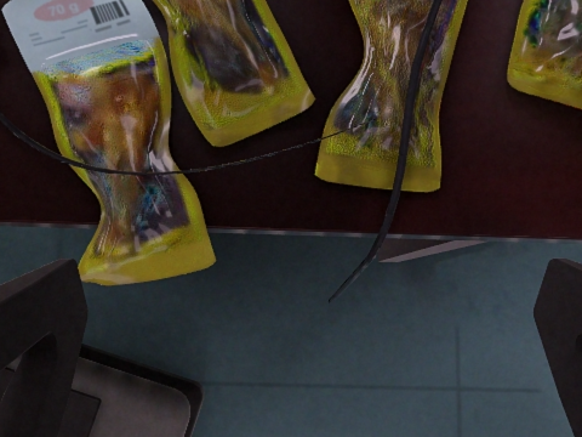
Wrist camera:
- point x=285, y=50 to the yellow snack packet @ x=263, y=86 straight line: 2.5 centimetres
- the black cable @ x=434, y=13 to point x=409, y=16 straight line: 3.0 centimetres
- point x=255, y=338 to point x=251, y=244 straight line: 18.5 centimetres
